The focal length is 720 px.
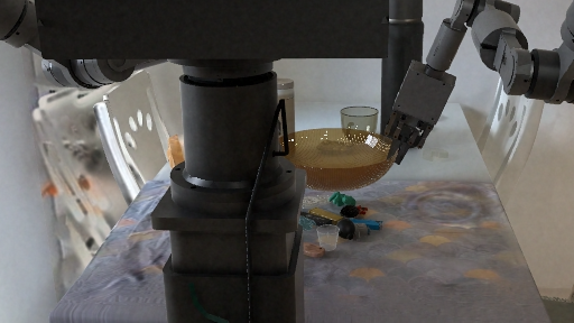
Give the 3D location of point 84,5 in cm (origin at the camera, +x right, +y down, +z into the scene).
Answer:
(-18.3, -14.1, 65.3)

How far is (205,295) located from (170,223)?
88mm

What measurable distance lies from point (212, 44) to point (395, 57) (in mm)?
1241

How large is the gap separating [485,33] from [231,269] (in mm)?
591

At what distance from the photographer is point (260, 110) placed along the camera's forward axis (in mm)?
720

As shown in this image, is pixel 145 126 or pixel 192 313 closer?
pixel 192 313

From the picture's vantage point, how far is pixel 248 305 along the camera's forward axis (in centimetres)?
75.3

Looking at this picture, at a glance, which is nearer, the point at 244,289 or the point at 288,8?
the point at 288,8

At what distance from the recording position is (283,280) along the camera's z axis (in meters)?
0.741

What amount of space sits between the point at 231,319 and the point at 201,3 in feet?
1.075

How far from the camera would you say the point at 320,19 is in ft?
2.091

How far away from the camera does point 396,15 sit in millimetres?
1804

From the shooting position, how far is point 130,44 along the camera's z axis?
2.169ft

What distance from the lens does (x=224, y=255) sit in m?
0.747

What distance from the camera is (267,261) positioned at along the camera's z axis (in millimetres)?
745

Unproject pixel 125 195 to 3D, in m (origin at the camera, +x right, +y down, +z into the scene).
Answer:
(-0.424, 0.090, 1.897)

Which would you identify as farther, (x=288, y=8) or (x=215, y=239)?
(x=215, y=239)

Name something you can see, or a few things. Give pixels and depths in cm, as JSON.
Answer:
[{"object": "teal green toy", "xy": [338, 200], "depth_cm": 154.3}, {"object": "small clear plastic cup", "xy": [331, 237], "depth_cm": 133.9}, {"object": "pink rounded oblong block", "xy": [307, 250], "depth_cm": 133.5}]
